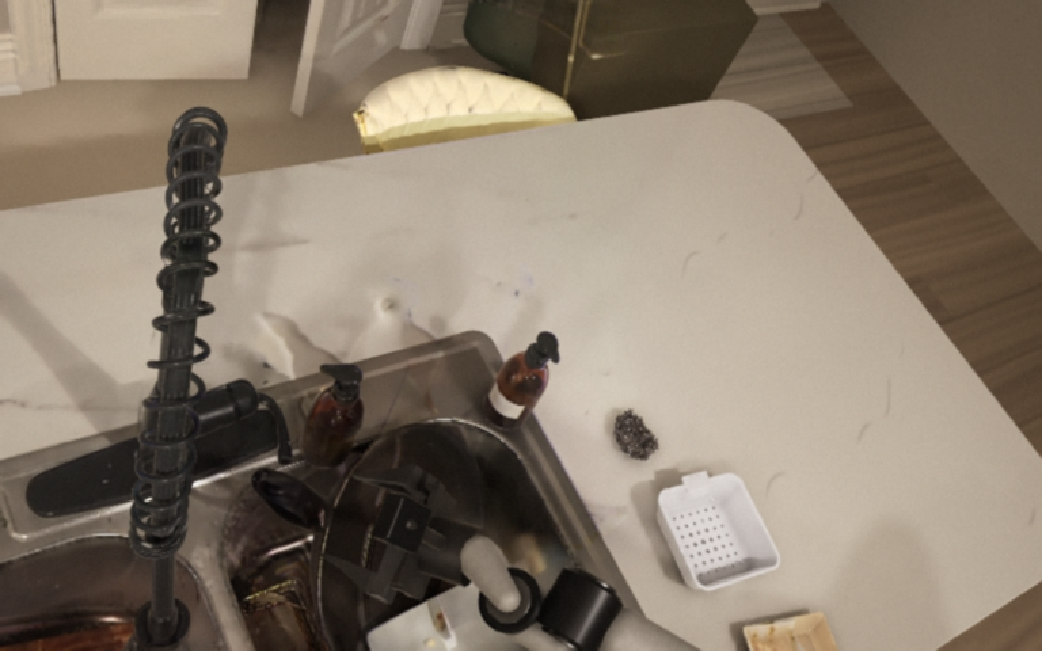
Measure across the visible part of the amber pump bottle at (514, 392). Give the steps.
Actual size ≈ 5.6 cm
Opposite edges: (493, 380), (535, 404)
Size in the image = √((535 − 493)² + (404 − 380)²) = 48 px
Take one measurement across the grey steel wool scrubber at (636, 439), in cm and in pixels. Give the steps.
Actual size ≈ 6.4 cm
Opposite edges: (618, 415), (648, 456)
Size in the image = √((648 − 618)² + (456 − 415)²) = 51 px
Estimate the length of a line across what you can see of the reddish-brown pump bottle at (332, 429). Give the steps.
Actual size ≈ 5.5 cm
Opposite edges: (306, 420), (356, 437)
Size in the image = √((356 − 306)² + (437 − 420)²) = 53 px
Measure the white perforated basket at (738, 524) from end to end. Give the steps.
Actual size ≈ 13.4 cm
Opposite edges: (689, 474), (738, 581)
Size in the image = √((738 − 689)² + (581 − 474)²) = 118 px
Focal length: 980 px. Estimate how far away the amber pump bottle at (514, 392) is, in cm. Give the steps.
Distance = focal length × actual size / size in the image = 980 × 5.6 / 48 = 114.3 cm
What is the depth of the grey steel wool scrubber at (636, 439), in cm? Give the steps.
Distance = focal length × actual size / size in the image = 980 × 6.4 / 51 = 123.0 cm
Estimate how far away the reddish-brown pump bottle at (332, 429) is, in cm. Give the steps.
Distance = focal length × actual size / size in the image = 980 × 5.5 / 53 = 101.7 cm
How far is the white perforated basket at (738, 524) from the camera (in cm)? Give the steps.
Distance = focal length × actual size / size in the image = 980 × 13.4 / 118 = 111.3 cm
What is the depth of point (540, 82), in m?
2.46
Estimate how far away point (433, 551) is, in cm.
90.8
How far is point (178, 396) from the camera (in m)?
0.48
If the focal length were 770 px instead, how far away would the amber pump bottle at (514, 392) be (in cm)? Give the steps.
Distance = focal length × actual size / size in the image = 770 × 5.6 / 48 = 89.8 cm
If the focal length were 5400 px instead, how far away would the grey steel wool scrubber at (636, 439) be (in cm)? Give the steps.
Distance = focal length × actual size / size in the image = 5400 × 6.4 / 51 = 677.6 cm
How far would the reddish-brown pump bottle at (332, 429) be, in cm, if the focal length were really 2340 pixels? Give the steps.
Distance = focal length × actual size / size in the image = 2340 × 5.5 / 53 = 242.8 cm
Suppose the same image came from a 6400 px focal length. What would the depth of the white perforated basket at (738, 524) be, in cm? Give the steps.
Distance = focal length × actual size / size in the image = 6400 × 13.4 / 118 = 726.8 cm
